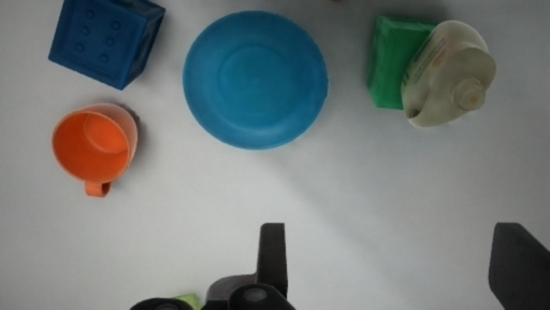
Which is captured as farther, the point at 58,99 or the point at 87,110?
the point at 58,99

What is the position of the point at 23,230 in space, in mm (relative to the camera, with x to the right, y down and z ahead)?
(-224, 67, 487)

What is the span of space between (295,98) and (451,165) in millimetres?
149

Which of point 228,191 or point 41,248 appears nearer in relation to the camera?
point 228,191

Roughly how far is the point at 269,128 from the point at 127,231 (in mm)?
177

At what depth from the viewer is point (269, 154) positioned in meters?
0.447

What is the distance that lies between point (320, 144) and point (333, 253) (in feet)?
0.336

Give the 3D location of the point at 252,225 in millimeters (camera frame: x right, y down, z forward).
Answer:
(-19, 61, 473)

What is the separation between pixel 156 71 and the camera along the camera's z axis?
0.425 m

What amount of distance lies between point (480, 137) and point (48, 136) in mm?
349

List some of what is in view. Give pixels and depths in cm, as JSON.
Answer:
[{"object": "blue dish", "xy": [255, 89], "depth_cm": 38.0}, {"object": "orange cup", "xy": [99, 159], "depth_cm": 44.1}, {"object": "dark blue block", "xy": [111, 52], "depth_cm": 36.9}]

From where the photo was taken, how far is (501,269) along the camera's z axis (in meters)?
0.156

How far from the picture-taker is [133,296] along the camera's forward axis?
1.665 ft

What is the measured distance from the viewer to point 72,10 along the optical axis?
35.9cm

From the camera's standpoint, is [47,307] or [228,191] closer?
[228,191]

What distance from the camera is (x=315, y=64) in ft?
1.211

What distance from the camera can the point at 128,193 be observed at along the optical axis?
0.467 m

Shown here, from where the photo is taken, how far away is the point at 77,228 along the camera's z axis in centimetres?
48.3
